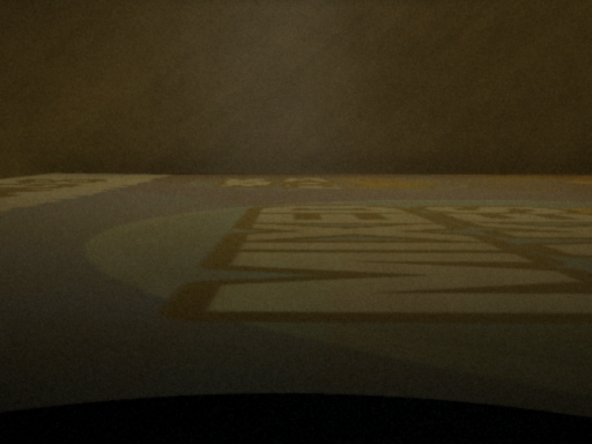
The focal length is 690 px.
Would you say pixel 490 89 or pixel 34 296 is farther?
pixel 490 89

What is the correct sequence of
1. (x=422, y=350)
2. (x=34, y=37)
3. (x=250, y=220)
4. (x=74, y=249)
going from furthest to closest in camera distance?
(x=34, y=37)
(x=250, y=220)
(x=74, y=249)
(x=422, y=350)

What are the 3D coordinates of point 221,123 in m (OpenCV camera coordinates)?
(-0.024, -0.032, 0.225)

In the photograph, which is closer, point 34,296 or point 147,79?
point 34,296

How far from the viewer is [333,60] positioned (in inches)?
8.81

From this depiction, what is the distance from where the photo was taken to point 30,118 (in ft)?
0.738

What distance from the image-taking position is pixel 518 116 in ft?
0.740

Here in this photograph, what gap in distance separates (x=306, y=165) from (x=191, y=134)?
39mm

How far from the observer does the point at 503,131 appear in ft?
0.742

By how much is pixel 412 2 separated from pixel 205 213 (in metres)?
0.166

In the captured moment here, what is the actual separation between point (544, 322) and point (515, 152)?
21.3 centimetres

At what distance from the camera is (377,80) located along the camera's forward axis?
0.736 ft

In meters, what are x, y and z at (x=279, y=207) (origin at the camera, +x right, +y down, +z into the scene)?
(-0.002, -0.002, 0.090)

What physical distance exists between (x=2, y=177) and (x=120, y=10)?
67mm

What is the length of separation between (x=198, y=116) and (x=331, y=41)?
0.163ft

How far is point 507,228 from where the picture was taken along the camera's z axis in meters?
0.062

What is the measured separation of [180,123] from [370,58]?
65mm

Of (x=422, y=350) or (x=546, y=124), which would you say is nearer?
(x=422, y=350)

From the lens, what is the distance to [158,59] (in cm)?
22.4

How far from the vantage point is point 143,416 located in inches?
0.83

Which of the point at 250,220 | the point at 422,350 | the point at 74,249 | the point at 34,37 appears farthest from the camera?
the point at 34,37

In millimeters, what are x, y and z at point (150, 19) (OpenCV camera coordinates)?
(-47, -66, 222)

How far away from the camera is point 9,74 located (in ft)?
0.734
